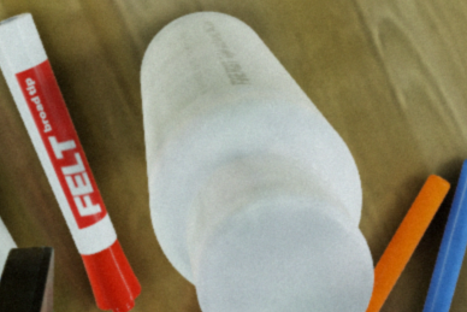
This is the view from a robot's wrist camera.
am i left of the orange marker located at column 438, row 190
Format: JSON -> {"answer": true}
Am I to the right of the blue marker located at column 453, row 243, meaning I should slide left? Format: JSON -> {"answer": false}
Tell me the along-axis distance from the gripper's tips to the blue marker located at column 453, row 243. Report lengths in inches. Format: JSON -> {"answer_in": 6.7}
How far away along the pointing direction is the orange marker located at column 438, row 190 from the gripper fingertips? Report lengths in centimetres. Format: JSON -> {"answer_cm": 17.1}
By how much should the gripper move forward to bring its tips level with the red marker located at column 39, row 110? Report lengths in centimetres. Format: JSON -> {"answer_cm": 16.2}
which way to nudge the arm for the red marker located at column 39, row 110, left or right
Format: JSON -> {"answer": "left"}
